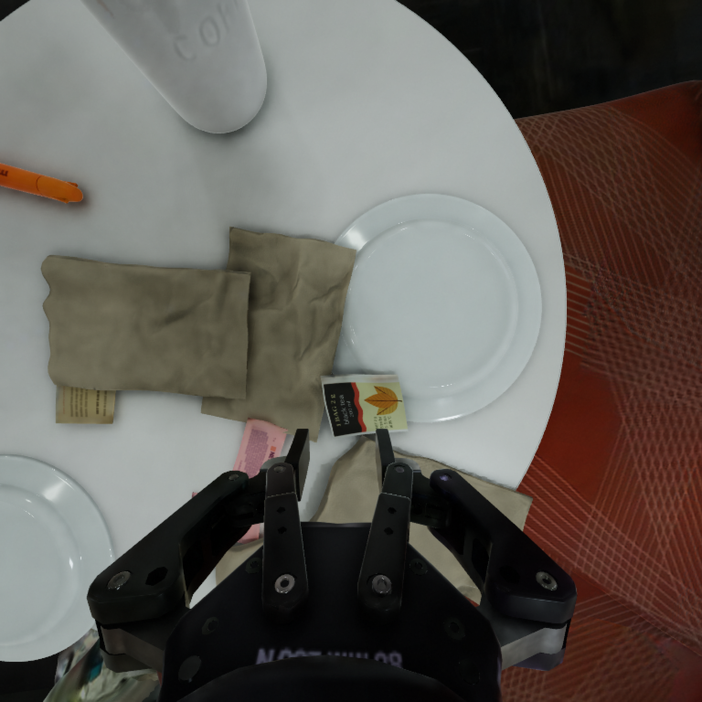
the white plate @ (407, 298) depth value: 235 millimetres
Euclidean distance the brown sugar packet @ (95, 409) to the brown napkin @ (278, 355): 164 millimetres
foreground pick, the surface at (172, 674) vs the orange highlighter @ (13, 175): The surface at (172, 674)
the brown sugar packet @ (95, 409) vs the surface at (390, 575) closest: The surface at (390, 575)
